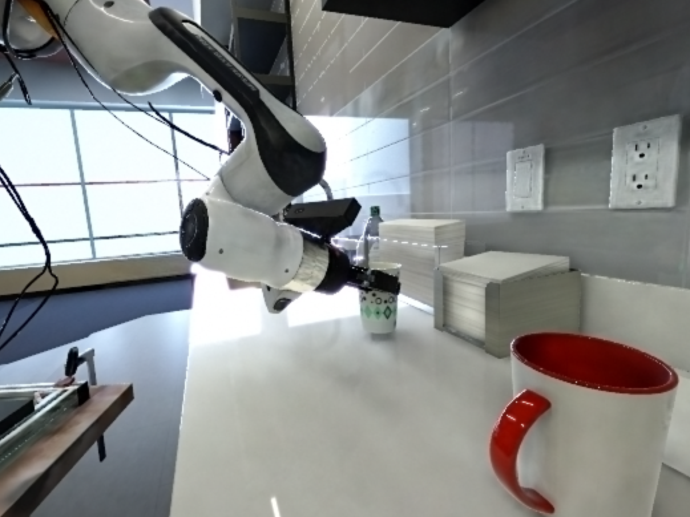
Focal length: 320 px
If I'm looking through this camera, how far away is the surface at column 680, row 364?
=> 45.3 cm or so.
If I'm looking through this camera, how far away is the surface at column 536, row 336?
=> 28.6 cm or so.
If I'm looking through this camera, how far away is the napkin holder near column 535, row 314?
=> 50.5 cm or so.
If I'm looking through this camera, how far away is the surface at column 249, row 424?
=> 34.4 cm or so.
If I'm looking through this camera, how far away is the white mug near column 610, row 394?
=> 20.6 cm or so.
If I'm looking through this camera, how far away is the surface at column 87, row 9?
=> 31.6 cm or so.
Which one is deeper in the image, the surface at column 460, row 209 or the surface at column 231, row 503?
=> It's the surface at column 460, row 209.
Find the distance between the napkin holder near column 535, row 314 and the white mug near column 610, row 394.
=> About 32.3 cm.
